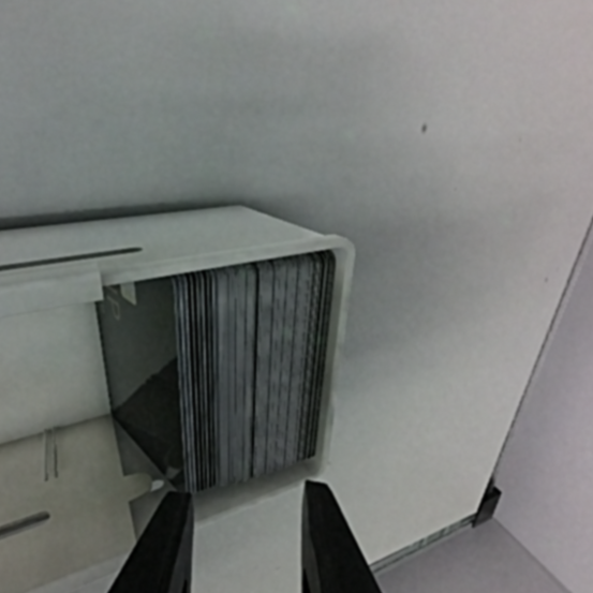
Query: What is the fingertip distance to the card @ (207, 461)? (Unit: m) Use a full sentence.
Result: Distance from the claw tips to the card @ (207, 461) is estimated at 0.049 m.
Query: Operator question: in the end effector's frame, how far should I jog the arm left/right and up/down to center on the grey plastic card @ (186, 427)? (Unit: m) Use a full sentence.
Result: The gripper should go 0.016 m to the left and 0.011 m down.
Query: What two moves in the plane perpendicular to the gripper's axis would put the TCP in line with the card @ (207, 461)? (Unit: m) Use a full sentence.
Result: Move the gripper 0.010 m to the left and 0.028 m down.
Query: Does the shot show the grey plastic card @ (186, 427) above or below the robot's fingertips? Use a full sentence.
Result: In the shot, the grey plastic card @ (186, 427) is above the robot's fingertips.
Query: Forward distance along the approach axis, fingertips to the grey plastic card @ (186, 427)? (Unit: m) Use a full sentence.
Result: The approach-axis offset between the TCP and the grey plastic card @ (186, 427) is 0.036 m.
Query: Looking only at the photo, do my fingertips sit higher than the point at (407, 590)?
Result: Yes.
